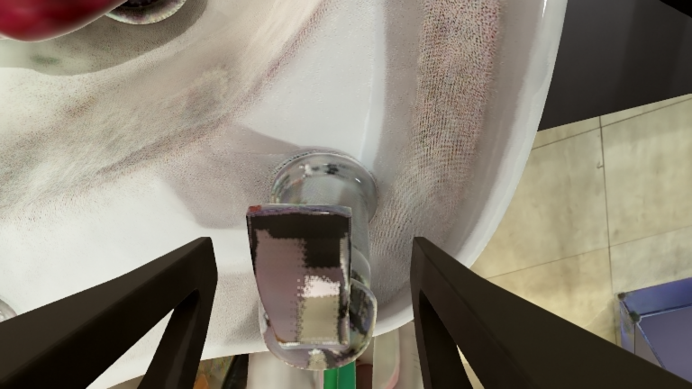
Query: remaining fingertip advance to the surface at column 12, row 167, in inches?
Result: Approx. 6.4 in
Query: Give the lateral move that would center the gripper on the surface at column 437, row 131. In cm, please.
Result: 4.5 cm to the right
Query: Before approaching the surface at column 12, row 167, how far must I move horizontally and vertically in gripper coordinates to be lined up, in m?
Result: 0.207 m to the left; 0.052 m down
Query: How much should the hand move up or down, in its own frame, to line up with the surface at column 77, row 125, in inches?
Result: 1.6 in down
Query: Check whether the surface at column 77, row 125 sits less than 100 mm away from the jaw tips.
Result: No
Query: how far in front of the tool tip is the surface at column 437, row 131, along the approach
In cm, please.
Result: Approx. 7.0 cm
